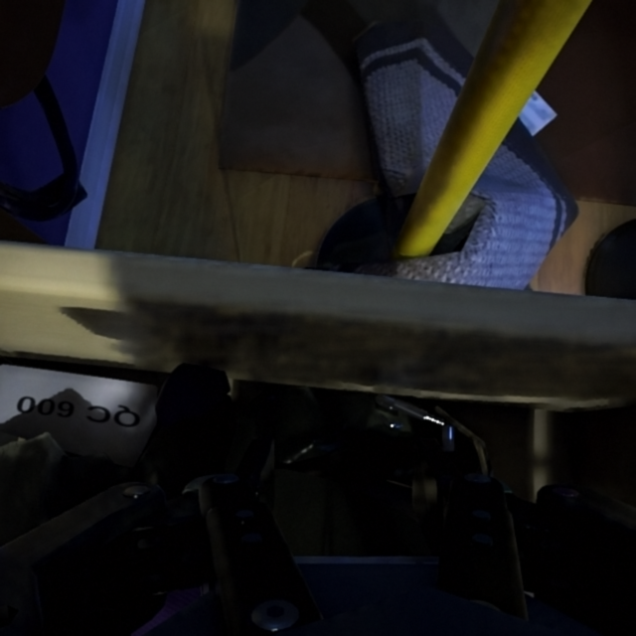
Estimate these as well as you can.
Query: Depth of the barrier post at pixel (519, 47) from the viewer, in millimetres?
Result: approx. 417 mm
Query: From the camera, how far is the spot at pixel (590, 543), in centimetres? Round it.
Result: approx. 11 cm
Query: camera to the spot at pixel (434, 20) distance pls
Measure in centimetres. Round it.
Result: approx. 125 cm
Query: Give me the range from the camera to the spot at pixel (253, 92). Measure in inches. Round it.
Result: approx. 48 in
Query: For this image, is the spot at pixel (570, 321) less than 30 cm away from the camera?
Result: yes
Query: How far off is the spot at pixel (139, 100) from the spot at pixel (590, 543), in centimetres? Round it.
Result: approx. 131 cm
